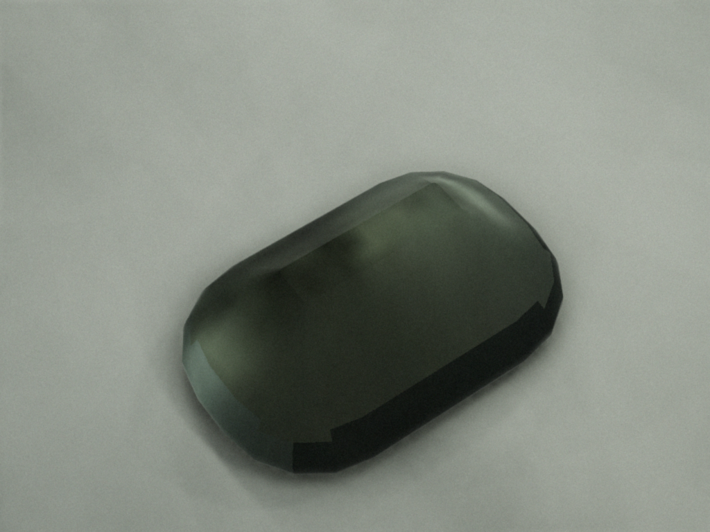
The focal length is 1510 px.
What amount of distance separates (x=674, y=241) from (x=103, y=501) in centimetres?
17.2

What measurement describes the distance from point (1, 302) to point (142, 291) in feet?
0.127

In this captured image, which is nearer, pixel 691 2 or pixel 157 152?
pixel 157 152

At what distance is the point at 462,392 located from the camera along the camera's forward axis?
1.260 ft

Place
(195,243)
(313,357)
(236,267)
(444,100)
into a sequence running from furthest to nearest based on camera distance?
(444,100), (195,243), (236,267), (313,357)

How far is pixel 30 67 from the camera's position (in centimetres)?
46.5

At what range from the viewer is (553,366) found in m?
0.400

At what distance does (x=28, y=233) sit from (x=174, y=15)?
93 millimetres

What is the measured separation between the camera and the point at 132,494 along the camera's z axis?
0.379 meters

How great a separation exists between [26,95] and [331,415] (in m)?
0.156

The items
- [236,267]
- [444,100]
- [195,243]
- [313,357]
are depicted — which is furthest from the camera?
[444,100]

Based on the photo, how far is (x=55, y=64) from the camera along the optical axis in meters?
0.466

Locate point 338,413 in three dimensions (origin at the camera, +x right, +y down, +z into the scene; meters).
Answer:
(-0.004, 0.036, 0.369)

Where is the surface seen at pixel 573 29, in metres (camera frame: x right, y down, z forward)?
(0.068, -0.074, 0.471)

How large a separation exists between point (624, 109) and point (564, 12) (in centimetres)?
4.3

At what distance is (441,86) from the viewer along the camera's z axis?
0.458 metres

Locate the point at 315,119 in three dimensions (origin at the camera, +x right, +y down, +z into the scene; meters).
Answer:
(-0.012, -0.044, 0.451)

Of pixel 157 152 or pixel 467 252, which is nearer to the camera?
pixel 467 252

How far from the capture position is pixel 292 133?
44.8cm

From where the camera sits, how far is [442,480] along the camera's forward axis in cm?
38.1

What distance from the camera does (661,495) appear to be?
1.238 feet

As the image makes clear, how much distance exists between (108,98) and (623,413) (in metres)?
0.181

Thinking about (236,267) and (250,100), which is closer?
(236,267)
